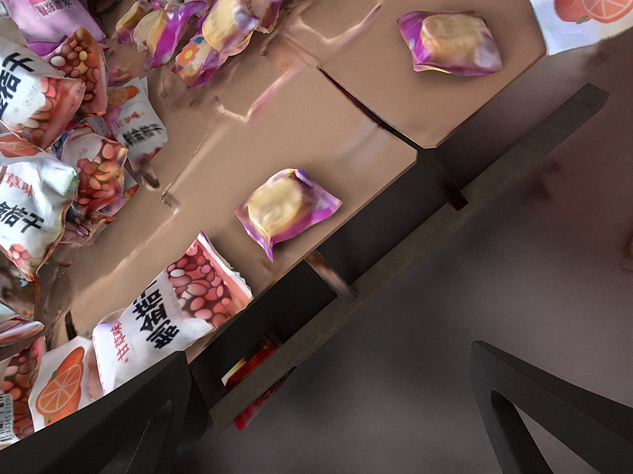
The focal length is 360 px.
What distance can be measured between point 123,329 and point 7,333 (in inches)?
5.23

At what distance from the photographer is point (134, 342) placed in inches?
8.32

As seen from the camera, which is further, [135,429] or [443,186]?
[443,186]

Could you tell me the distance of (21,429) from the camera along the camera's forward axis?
0.264 meters

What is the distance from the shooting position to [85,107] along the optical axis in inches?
11.39

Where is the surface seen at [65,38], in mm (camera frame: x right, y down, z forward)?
(-286, -226, 411)

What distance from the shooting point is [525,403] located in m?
0.086

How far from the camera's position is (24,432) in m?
0.264

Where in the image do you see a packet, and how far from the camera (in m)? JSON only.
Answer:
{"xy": [106, 180], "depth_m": 0.290}

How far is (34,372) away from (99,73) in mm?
246

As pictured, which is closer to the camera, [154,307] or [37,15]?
[154,307]

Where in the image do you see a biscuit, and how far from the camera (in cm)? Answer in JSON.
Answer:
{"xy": [260, 216], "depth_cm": 23.2}

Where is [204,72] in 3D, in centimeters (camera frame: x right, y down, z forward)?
(-9.4, -13.7, 30.1)

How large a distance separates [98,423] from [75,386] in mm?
198

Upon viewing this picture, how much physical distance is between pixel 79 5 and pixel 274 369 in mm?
630

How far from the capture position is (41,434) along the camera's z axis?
0.219 ft

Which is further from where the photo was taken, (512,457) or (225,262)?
(225,262)

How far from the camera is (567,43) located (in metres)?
0.214

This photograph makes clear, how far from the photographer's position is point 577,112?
25.15 inches
